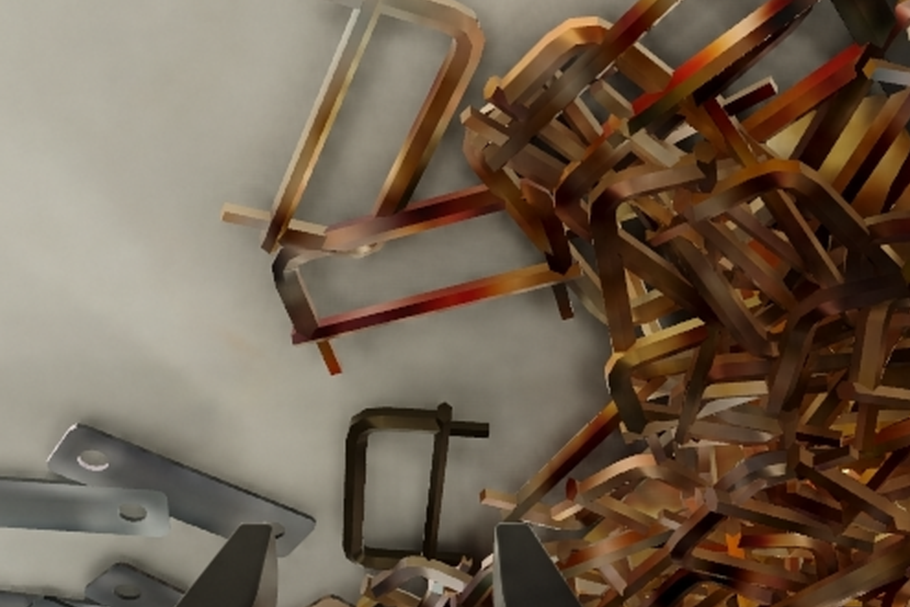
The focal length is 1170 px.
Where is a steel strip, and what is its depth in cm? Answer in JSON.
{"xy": [236, 503], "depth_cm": 16.2}
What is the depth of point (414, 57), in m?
0.118
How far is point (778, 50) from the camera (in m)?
0.118
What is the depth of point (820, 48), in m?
0.117
